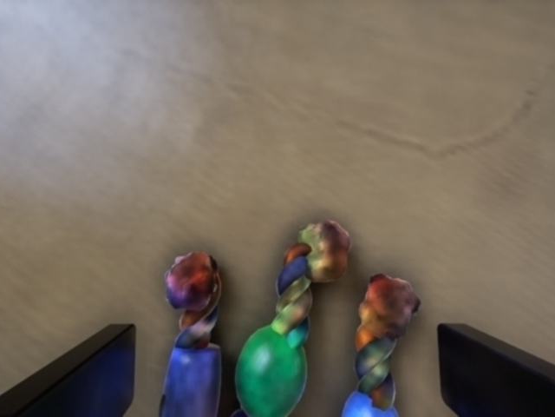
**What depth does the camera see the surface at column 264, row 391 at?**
0.066 m

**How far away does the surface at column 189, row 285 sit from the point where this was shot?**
0.075 m

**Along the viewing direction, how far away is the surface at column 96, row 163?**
0.085 m

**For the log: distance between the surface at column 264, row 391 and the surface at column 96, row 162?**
0.093 m

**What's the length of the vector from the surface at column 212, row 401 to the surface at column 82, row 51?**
0.129 m

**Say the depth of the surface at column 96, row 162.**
0.085 m

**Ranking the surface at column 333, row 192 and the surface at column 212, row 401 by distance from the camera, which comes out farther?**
the surface at column 333, row 192

